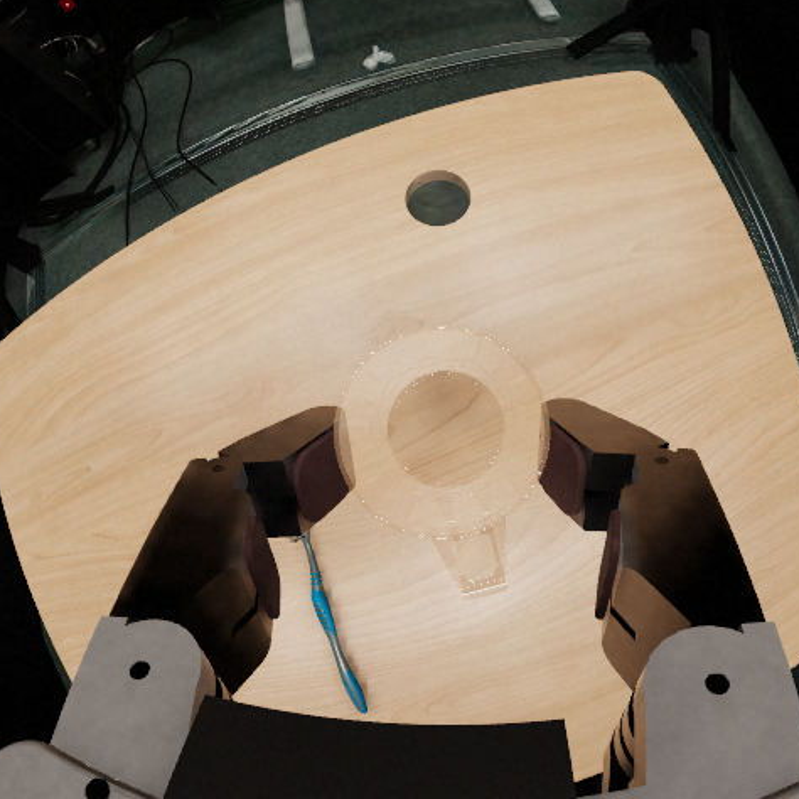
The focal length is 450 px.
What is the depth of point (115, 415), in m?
0.31
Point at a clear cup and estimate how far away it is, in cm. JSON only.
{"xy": [482, 435], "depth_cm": 25.2}
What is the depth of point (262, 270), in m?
0.32
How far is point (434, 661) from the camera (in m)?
0.30
